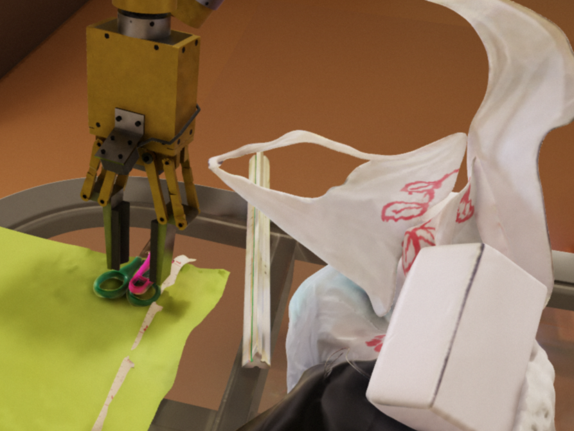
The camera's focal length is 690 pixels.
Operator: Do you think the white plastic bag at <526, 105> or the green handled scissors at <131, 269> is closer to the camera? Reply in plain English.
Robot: The white plastic bag, I think.
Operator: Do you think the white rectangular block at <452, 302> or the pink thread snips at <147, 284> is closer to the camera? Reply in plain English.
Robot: The white rectangular block, I think.
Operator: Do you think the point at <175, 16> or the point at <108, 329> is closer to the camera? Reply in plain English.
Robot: The point at <108, 329>, I think.
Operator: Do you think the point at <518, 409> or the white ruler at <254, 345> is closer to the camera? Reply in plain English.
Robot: The point at <518, 409>, I think.
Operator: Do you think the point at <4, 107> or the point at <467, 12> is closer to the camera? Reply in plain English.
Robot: The point at <467, 12>, I think.
